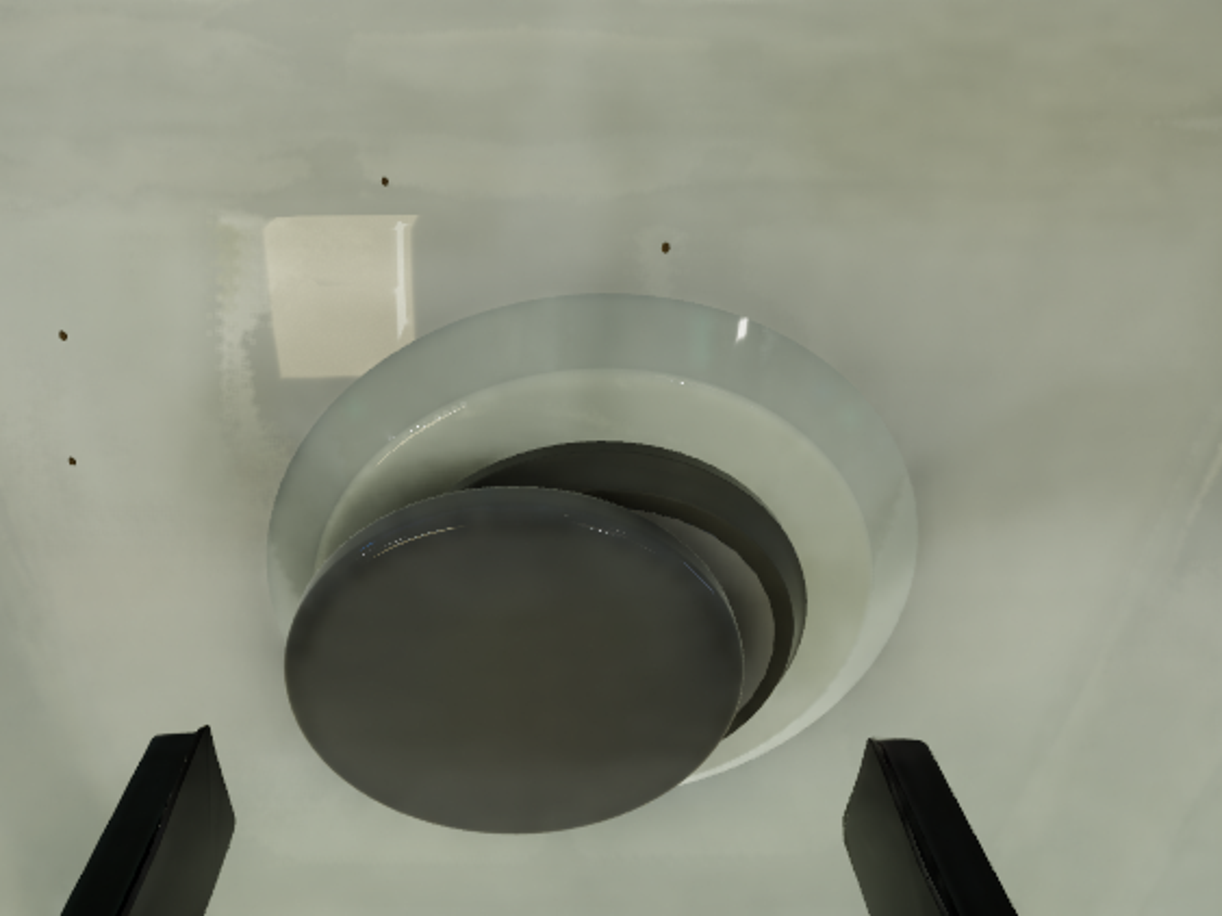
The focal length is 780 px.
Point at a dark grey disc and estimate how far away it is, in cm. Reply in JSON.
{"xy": [565, 615], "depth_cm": 11.3}
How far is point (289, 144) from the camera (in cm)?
9.9
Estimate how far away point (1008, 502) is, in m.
0.131
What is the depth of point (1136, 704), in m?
0.147
